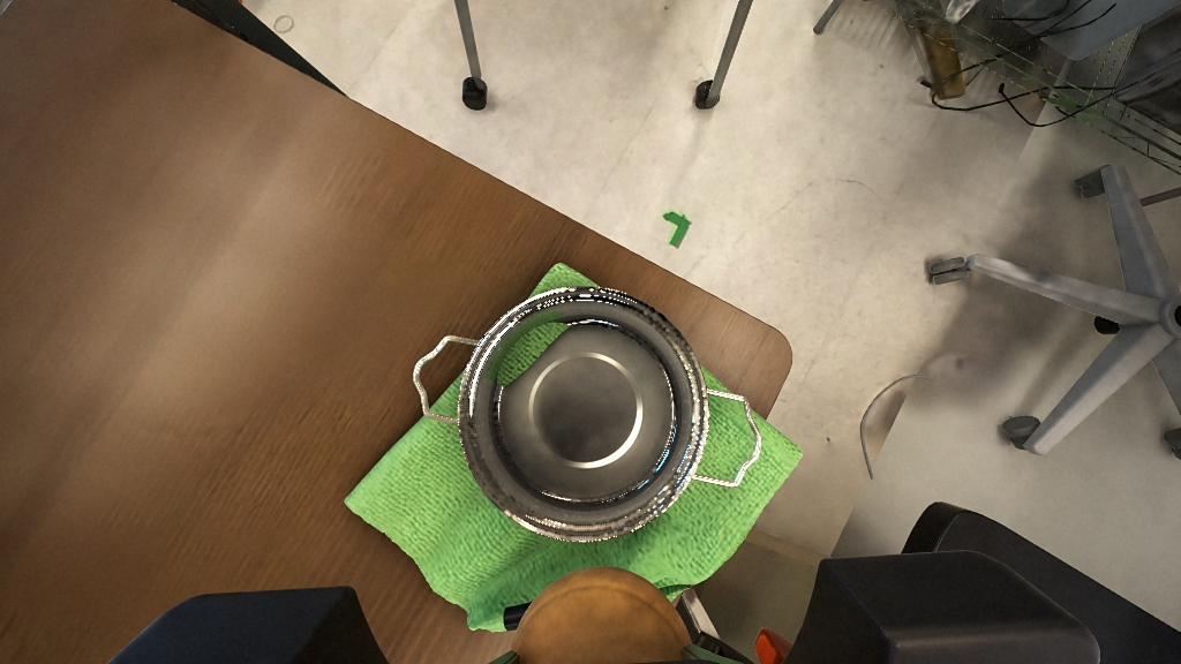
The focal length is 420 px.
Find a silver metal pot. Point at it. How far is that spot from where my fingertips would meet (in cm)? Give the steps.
Where the fingertips would meet: pixel (596, 652), depth: about 13.3 cm
Silver metal pot: pixel (593, 389), depth: about 19.5 cm
Ahead = object depth - fingertip depth = 19.5 - 13.3 = 6.2 cm
Right of the fingertips: about -0.1 cm
Down from the fingertips: about -7.6 cm
Total distance = sqrt(ahead^2 + right^2 + down^2) = sqrt(6.2^2 + (-0.1)^2 + (-7.6)^2) = 9.8 cm
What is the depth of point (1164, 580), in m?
0.94
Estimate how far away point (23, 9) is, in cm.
21.7
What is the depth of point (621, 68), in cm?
98.9
